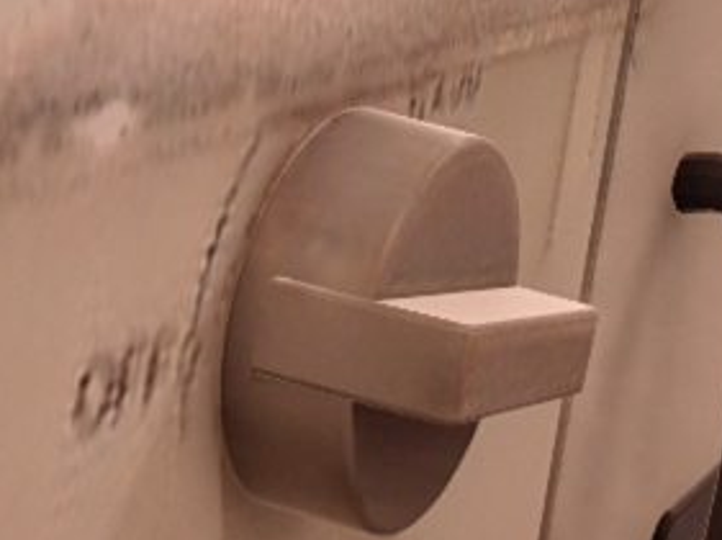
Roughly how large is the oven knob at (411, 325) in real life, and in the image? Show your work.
Real size ≈ 3.8 cm
Opposite edges: (358, 529), (462, 131)
Size in the image = √((462 - 358)² + (529 - 131)²) = 411 px
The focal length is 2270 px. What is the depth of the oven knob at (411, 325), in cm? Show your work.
Depth = focal length · real size / size in the image = 2270 · 3.8 / 411 = 21.0 cm
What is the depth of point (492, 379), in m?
0.20
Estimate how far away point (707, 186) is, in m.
0.33
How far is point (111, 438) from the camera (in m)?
0.19
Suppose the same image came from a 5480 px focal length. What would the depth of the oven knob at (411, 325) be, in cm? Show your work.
Depth = focal length · real size / size in the image = 5480 · 3.8 / 411 = 50.7 cm
